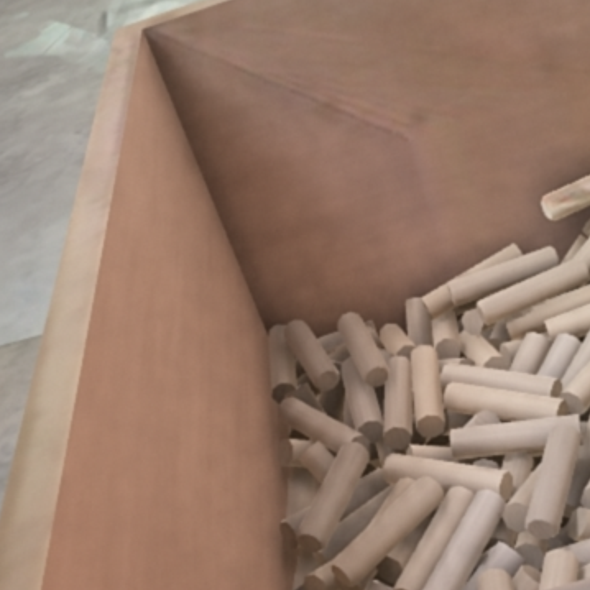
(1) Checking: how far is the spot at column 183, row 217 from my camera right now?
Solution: 15.0 inches
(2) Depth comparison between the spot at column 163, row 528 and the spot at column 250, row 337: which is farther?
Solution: The spot at column 250, row 337
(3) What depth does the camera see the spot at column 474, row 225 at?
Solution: 17.9 inches
